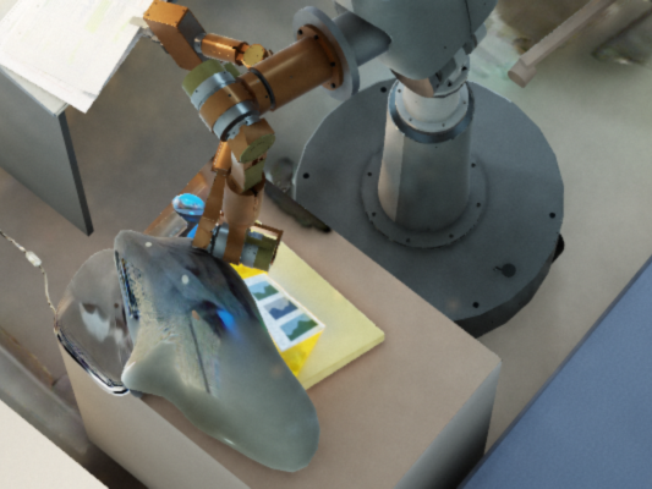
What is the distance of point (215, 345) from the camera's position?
429.7 centimetres

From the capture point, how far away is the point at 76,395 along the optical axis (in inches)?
192.07

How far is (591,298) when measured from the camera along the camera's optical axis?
527.5cm

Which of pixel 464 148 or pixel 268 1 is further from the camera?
pixel 268 1

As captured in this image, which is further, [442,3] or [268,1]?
[268,1]

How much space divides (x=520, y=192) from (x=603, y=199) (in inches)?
16.19

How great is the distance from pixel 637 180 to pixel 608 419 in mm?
850

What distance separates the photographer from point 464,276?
16.195ft

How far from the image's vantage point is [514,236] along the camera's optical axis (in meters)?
4.97

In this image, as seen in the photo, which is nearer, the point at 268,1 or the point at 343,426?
the point at 343,426

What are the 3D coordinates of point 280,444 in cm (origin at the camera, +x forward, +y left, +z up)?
(429.6, 7.8, -34.5)

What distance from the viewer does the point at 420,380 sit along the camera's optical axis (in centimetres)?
449.0

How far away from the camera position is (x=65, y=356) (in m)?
4.65

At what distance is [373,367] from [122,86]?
123.5 cm

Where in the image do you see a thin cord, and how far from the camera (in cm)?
(33, 258), 476.0 cm

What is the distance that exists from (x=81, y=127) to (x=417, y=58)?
56.40 inches

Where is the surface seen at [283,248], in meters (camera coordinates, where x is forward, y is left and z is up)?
(4.541, 0.078, -0.008)

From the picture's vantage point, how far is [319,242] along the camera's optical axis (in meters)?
4.59
